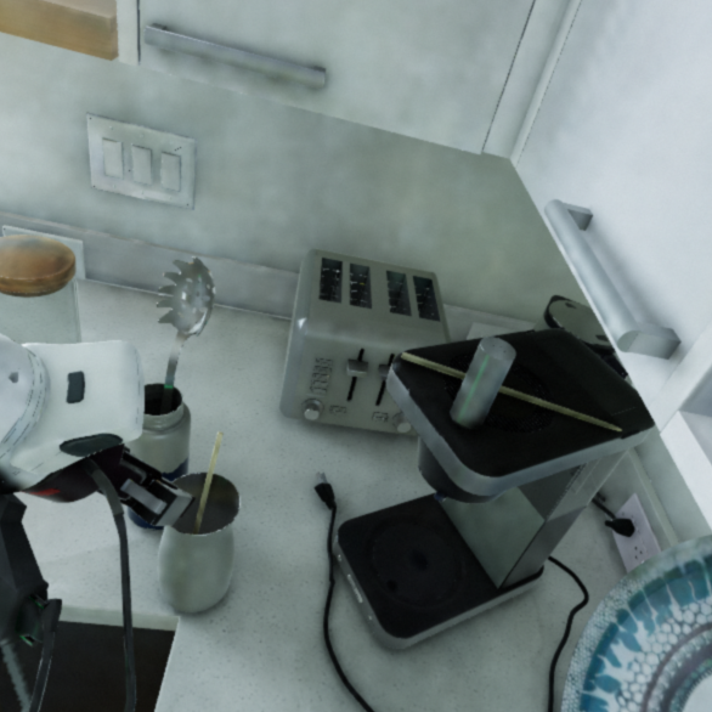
**what is distance between the steel cylinder located at column 489, row 360 and the black power cord located at column 327, row 490
I need it in m.**
0.436

**Give the 3D distance separating the pasta server utensil located at column 196, row 266 and the surface at column 210, row 667. I need it in m.**
0.443

**Out of the black power cord located at column 327, row 490 and the steel cylinder located at column 489, row 360, which is closer in?**
steel cylinder

**How far does the camera sit from the pasta server utensil located at column 196, row 266? I need it in m.**
0.657

**farther from camera: the surface at column 552, row 666 than the surface at column 695, row 267? True or false?**
true

